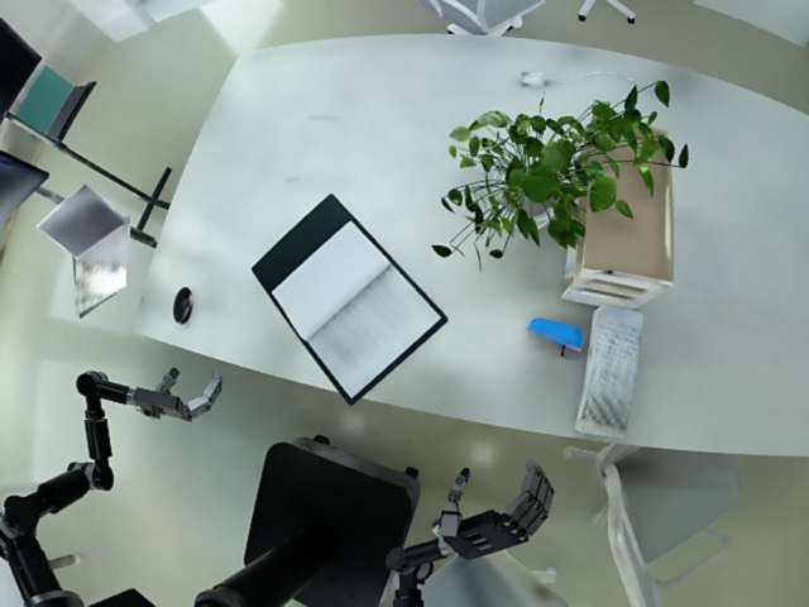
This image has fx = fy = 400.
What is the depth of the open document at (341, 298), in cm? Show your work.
Real size ≈ 31.7 cm
Opposite edges: (298, 338), (390, 256)
Apparent size = sqrt((390 - 298)^2 + (338 - 256)^2) = 123 px
Depth = focal length * real size / apparent size = 400 * 31.7 / 123 = 103.1 cm
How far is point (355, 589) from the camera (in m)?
1.172
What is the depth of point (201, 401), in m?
0.891
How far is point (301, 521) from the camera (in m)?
1.264
